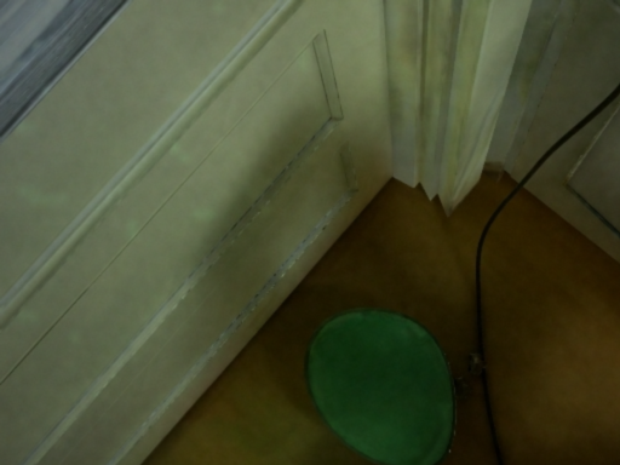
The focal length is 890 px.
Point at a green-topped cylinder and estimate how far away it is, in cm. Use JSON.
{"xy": [391, 396], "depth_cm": 145.0}
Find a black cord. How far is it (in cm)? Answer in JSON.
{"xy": [567, 135], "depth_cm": 113.6}
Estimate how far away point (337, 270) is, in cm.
173.0
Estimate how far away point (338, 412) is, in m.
1.449
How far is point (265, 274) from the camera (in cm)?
149.6
